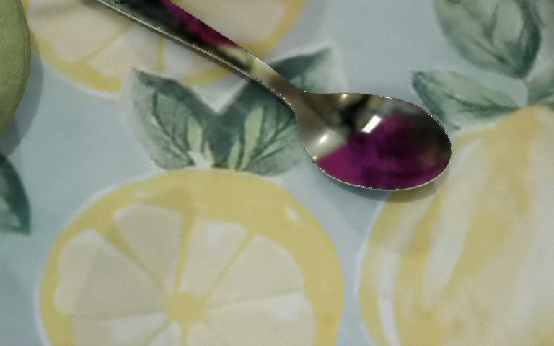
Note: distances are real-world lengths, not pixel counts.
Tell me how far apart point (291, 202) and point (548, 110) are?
7.5 cm

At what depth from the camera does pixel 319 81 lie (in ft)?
1.89

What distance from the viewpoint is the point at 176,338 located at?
1.783 ft

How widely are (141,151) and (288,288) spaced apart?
2.25 inches

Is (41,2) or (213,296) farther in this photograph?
(41,2)

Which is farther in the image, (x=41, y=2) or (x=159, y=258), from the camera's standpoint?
(x=41, y=2)

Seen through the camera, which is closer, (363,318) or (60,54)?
(363,318)

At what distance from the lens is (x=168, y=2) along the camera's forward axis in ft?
1.91

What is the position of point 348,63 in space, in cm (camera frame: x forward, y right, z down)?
(57.7, 2.0, -3.0)

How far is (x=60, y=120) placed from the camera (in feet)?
1.88

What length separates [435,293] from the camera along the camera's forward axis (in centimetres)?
54.7

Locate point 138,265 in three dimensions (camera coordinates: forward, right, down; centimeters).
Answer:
(55.3, -3.7, 2.4)

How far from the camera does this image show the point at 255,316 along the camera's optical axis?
54.5 cm

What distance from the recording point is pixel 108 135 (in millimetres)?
570

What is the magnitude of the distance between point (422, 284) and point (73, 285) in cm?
9.1

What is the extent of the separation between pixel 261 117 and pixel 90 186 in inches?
1.97

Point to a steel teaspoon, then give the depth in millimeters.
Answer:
(382,157), 555 millimeters

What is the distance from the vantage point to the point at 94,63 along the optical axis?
1.903 feet
